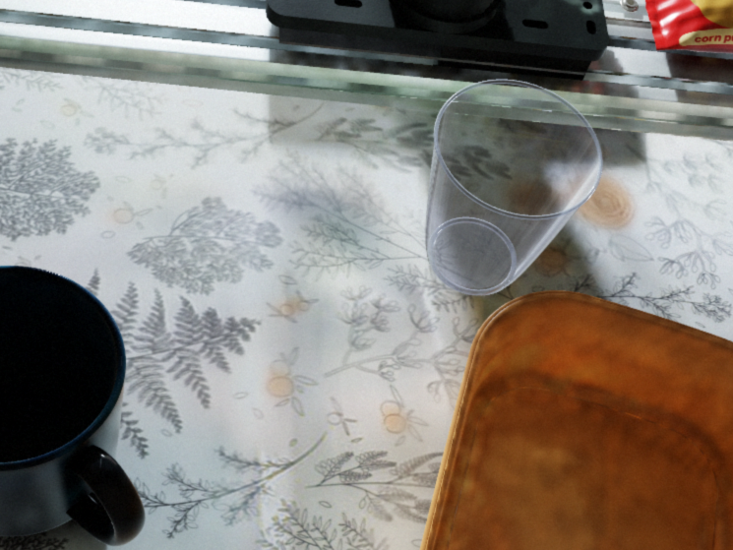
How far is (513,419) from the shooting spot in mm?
610

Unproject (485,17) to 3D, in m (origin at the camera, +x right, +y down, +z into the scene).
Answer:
(0.068, -0.146, 0.710)

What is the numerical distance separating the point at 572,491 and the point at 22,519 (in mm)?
251

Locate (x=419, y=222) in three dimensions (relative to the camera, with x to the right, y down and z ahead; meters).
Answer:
(0.029, -0.028, 0.669)

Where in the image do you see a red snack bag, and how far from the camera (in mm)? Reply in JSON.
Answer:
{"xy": [686, 15], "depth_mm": 760}

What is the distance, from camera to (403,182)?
0.68 meters

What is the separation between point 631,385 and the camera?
614mm

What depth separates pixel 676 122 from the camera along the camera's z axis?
30.23 inches

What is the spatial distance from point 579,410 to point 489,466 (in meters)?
0.06

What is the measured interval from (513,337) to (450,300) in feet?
0.21

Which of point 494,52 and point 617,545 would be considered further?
point 494,52

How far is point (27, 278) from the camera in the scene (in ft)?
1.71

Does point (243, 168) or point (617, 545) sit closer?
point (617, 545)

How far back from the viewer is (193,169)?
0.66m

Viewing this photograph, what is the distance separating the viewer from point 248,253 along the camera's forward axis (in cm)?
64.1

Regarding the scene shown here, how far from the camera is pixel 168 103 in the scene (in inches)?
26.91

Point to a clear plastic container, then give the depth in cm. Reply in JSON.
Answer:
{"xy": [503, 178], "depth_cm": 65.3}

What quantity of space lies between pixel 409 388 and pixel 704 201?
222 millimetres

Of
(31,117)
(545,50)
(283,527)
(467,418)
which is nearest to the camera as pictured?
(283,527)
